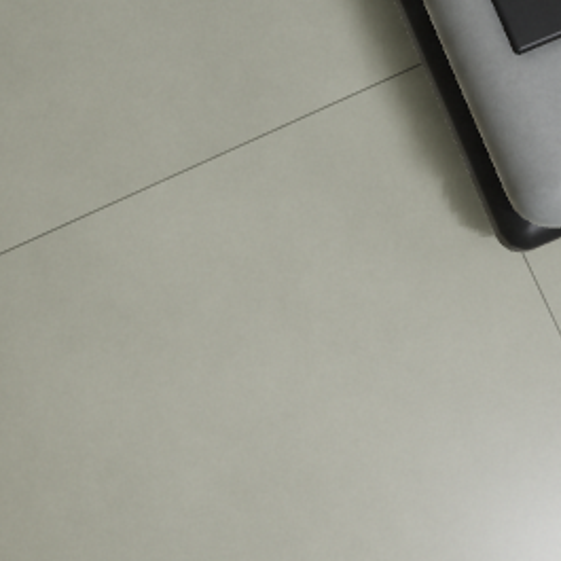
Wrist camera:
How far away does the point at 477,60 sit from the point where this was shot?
Close to 846 mm.

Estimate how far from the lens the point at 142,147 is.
I'd estimate 1029 mm.

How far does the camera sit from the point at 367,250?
The camera is 1016 mm from the point at 367,250.

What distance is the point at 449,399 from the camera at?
About 1005 mm.

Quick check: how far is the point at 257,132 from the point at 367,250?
I'd say 155 mm.

